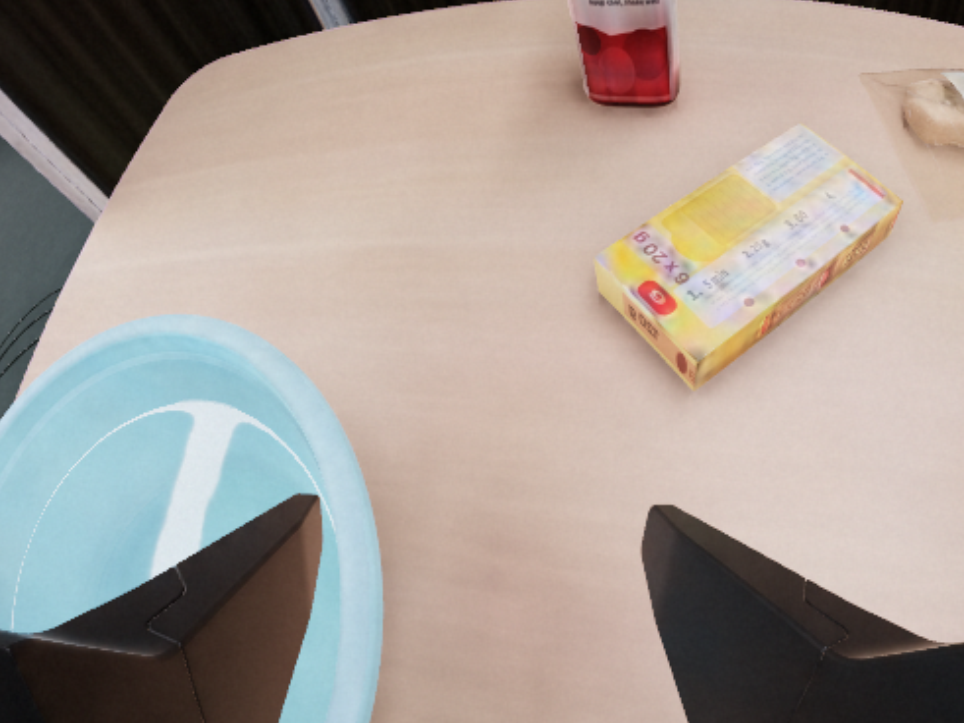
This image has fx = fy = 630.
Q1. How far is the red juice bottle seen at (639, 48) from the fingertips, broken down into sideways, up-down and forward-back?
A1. Looks like 10.0 centimetres to the right, 14.1 centimetres up and 26.3 centimetres forward.

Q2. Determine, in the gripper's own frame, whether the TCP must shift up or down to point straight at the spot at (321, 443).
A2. In the tool frame, the vertical direction toward the spot at (321, 443) is down.

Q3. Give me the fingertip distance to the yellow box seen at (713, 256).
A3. Distance is 21.2 centimetres.

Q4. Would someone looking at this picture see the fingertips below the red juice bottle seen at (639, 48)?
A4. Yes.

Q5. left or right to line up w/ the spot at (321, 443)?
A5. Left, judging by the image.

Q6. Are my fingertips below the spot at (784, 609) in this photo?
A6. No.

